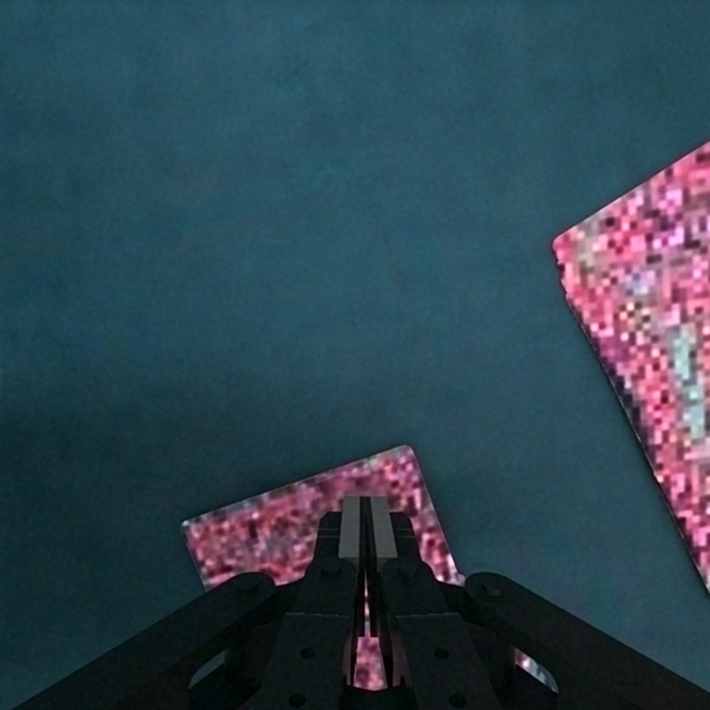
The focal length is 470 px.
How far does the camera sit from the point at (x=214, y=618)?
3.7 in

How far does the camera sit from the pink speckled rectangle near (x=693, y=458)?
6.2 in

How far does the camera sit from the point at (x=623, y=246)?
5.9 in

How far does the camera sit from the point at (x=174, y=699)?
3.3 in

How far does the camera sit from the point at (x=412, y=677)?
2.9 in

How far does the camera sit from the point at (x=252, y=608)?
3.8 in

